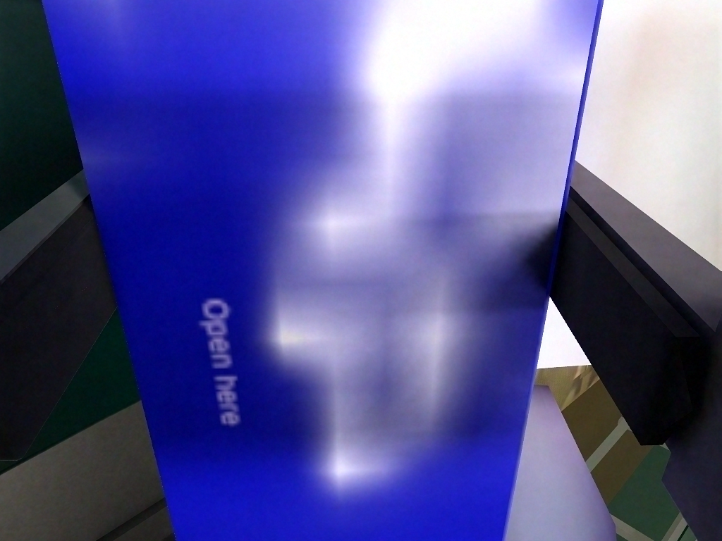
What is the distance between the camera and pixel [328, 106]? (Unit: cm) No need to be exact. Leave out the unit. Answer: 6
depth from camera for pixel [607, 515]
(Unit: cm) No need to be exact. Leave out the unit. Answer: 13
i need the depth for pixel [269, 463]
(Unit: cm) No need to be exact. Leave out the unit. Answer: 9
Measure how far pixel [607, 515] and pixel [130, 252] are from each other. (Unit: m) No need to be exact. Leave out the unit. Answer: 0.12
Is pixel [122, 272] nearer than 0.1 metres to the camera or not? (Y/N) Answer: Y
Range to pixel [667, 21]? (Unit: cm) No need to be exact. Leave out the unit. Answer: 13
